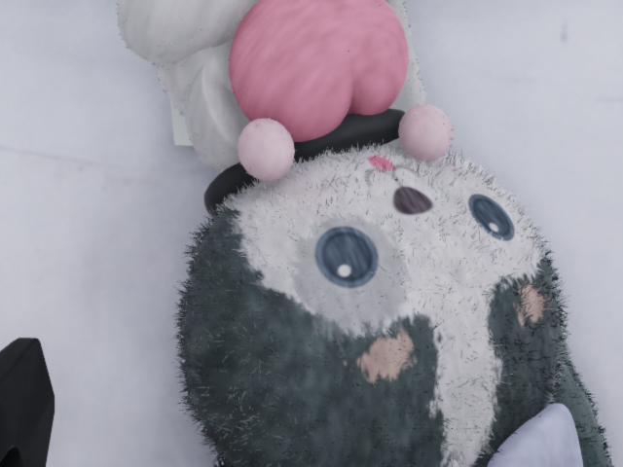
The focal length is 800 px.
<question>camera to pixel (415, 169) distance pls
I need it in centimetres.</question>
<answer>12.6</answer>
<question>Is the gap between the camera and pixel (478, 306) smaller than 6.7 centimeters? Yes or no?</question>
<answer>No.</answer>
<question>please estimate depth for pixel (332, 193)
I need it in centimetres.</question>
<answer>11.4</answer>
<question>What depth would a depth sensor at the camera report for pixel (292, 102) (centimetres)?</question>
<answer>11.7</answer>
<question>Pixel (211, 155): less than 20 centimeters from camera? Yes or no?</question>
<answer>Yes.</answer>
<question>Work out how far pixel (346, 446) is from the camera's viewpoint. I need it in centimetres.</question>
<answer>11.1</answer>
